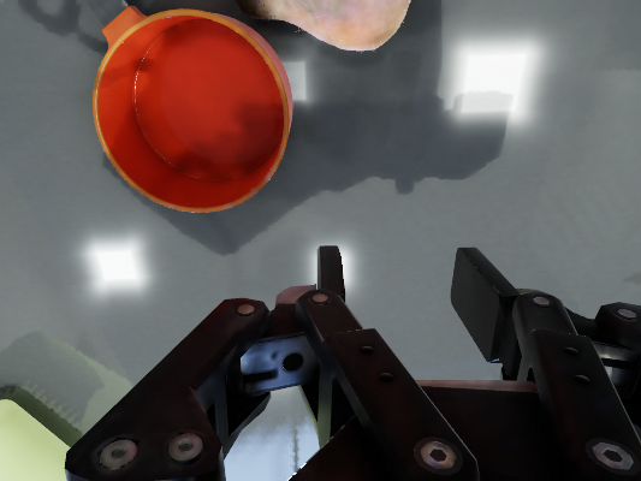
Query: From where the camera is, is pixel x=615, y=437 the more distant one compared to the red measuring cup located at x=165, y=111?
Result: No.
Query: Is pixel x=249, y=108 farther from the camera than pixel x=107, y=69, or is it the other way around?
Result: Pixel x=249, y=108 is further.
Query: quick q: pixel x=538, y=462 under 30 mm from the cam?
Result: No.
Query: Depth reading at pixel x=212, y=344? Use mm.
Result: Pixel x=212, y=344 sits about 102 mm away.
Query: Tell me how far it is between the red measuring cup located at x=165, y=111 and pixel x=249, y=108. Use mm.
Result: About 37 mm apart.
